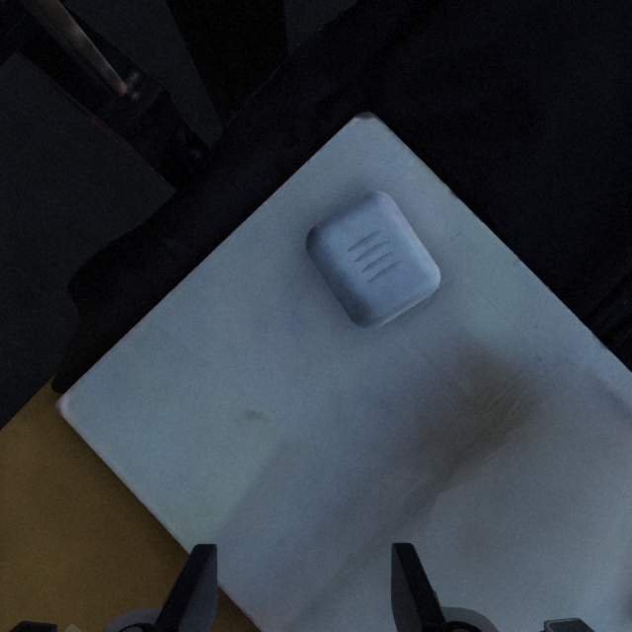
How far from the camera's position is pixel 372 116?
0.18m

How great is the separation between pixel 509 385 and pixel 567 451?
39 millimetres

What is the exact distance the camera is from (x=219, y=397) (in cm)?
18.0

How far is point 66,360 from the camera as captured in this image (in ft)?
0.60

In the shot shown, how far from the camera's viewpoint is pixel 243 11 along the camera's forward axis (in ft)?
0.95

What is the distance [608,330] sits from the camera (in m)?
0.19

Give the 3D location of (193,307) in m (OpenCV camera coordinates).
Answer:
(-0.057, -0.004, 0.181)

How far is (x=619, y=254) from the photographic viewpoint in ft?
0.60

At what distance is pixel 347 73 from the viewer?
17.7cm

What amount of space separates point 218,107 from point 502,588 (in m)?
0.45

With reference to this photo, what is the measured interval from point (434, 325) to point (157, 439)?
0.448 feet

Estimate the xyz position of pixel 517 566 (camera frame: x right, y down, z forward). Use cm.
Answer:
(9.0, 11.2, 17.6)

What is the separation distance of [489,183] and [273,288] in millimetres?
112

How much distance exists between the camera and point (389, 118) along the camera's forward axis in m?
0.19
